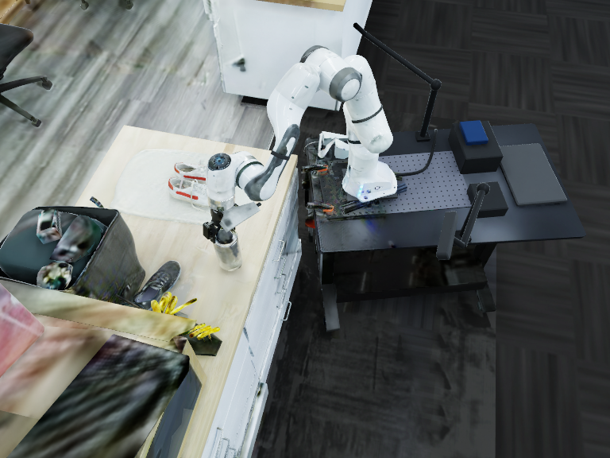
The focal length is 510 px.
Query: hey which is further back, the point at (x=104, y=456) or the cabinet drawer at (x=243, y=345)
Reply in plain English.
Result: Out of the point at (x=104, y=456) and the cabinet drawer at (x=243, y=345), the one further from the camera is the cabinet drawer at (x=243, y=345).
Query: Find the depth of the shut laptop at (x=518, y=161). Reply in plain English.
Result: From the viewpoint of this photo, the shut laptop at (x=518, y=161) is 7.2 feet away.
Query: Please verify whether the lens is less than 3 feet from the point at (x=35, y=294). (Y/N)
Result: N
Query: Verify: the point at (x=167, y=315) has smaller depth from the camera than the point at (x=463, y=253). (Y/N)
Result: Y
Query: Please estimate how far the cabinet drawer at (x=243, y=345) lies from the shut laptop at (x=518, y=161). Reply in plain English.
Result: A string stretched from the cabinet drawer at (x=243, y=345) to the shut laptop at (x=518, y=161) would measure 4.5 feet.
Query: Distance from camera: which is greater, the point at (x=286, y=324) or the point at (x=43, y=381)? Reply in plain English.
Result: For the point at (x=286, y=324) versus the point at (x=43, y=381), the deeper object is the point at (x=286, y=324).
Query: 10 feet: is the point at (x=442, y=284) farther than that from the camera? (Y/N)
Result: N
